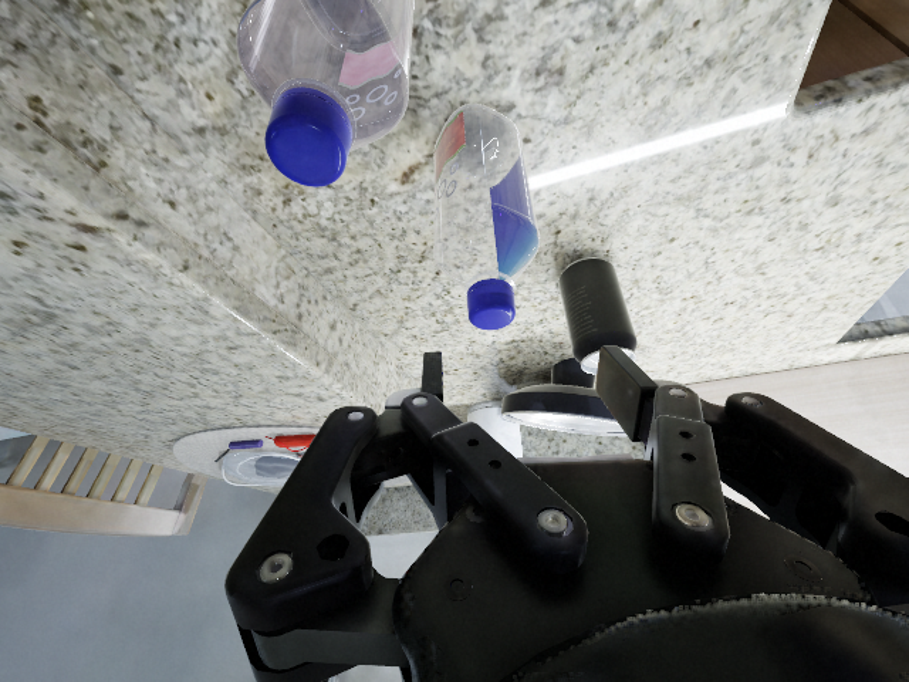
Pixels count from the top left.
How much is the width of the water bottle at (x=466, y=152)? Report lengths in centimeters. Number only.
6.9
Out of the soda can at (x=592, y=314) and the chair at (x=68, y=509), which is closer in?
soda can
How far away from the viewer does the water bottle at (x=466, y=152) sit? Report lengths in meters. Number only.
0.270
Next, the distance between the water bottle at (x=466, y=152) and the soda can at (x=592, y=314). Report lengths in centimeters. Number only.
21.8
